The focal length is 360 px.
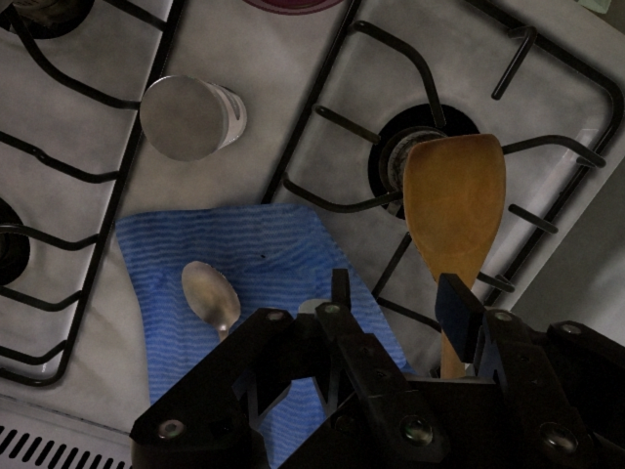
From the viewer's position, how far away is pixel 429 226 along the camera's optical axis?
268mm

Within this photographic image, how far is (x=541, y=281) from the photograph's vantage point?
0.424 metres

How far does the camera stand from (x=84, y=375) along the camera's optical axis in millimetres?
347

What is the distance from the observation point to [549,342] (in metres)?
0.115

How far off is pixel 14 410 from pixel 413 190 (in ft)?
1.349

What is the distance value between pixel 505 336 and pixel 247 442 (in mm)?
80

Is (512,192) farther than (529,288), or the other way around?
(529,288)

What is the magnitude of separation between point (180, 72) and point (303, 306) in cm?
21.2

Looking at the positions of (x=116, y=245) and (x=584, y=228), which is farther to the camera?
(x=584, y=228)

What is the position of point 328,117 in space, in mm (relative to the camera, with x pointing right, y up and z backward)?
(11, 80, -249)

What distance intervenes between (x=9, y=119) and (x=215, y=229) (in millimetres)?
185

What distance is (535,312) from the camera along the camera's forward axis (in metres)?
0.414

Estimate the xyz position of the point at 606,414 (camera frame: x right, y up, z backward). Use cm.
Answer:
(8.8, -5.4, -10.8)

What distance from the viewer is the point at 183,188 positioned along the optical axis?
11.41 inches

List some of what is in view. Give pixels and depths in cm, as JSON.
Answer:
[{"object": "wooden spatula", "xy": [469, 195], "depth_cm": 26.0}, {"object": "stove grate", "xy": [616, 93], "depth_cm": 27.5}, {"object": "spoon", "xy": [219, 295], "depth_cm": 28.1}]

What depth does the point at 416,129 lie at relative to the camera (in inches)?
12.24

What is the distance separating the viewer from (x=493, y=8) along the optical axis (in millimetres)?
253

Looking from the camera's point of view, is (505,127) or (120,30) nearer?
(120,30)
